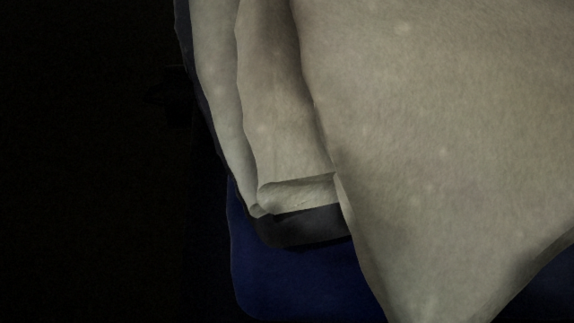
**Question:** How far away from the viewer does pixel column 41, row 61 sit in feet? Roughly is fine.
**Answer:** 5

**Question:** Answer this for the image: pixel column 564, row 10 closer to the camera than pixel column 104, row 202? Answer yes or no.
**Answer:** yes

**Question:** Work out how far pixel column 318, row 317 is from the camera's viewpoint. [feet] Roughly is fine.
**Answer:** 2

